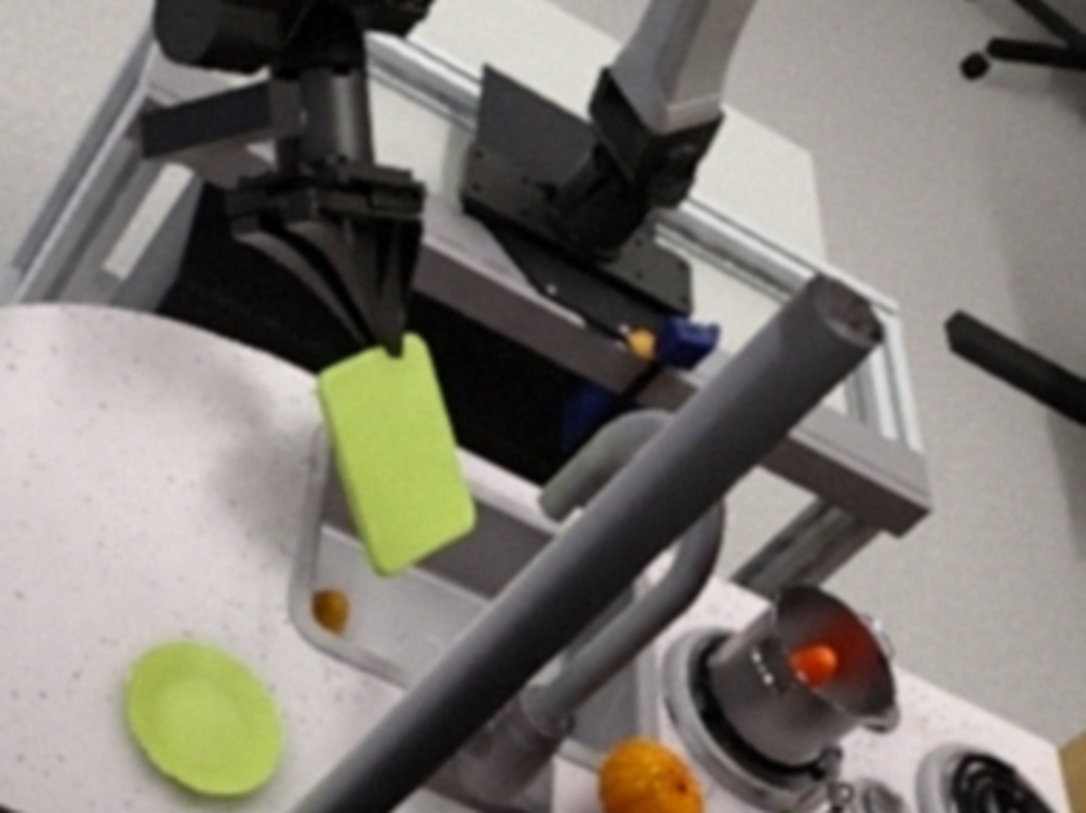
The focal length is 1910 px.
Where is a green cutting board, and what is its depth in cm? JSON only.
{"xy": [366, 429], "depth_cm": 105.1}
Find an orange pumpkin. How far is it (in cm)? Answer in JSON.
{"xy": [628, 794], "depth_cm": 103.1}
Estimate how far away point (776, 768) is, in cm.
114.0
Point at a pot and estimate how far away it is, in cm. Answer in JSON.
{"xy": [773, 711], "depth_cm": 111.7}
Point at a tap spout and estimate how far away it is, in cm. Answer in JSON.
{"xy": [662, 611], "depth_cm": 91.6}
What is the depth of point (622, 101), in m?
1.293
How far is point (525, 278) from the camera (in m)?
1.342
